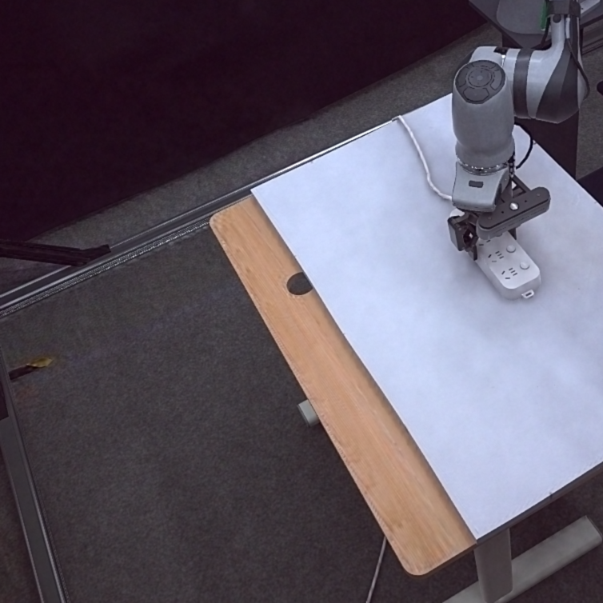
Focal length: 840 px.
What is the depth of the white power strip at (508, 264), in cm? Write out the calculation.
Physical size ≈ 7.3 cm
Edge pixels: (490, 279), (525, 252)
Size in pixels = sqrt((525 - 490)^2 + (279 - 252)^2) = 44 px
Distance from the camera = focal length * physical size / size in pixels = 840 * 7.3 / 44 = 139.4 cm
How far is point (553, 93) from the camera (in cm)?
117.7
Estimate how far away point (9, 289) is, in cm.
242.2
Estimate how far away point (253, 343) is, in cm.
220.8
